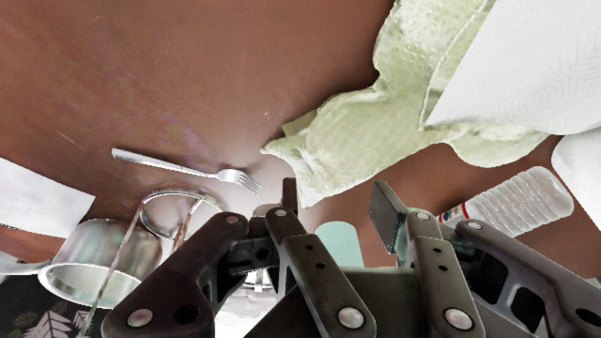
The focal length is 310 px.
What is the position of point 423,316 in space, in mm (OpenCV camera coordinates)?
(31, 38, 81)

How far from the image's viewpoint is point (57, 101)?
0.331 meters

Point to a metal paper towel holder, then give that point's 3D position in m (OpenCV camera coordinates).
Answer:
(177,236), at (-0.180, 0.098, 0.461)

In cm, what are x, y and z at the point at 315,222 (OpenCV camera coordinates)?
(2.4, 8.3, 48.1)

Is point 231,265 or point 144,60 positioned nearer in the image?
point 231,265

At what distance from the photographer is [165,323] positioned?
0.234 feet

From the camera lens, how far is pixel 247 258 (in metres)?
0.117

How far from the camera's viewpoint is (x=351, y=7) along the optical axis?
26.2cm

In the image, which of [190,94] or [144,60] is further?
[190,94]

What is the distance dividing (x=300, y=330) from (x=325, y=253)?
2.3 centimetres

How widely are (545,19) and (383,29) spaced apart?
111 mm

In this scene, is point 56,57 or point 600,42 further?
point 56,57

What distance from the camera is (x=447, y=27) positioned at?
0.780ft

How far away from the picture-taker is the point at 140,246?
0.472 metres

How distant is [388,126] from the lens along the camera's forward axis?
0.291m

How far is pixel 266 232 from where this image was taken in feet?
0.391

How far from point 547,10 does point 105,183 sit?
19.30 inches

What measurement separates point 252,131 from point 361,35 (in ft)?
0.506
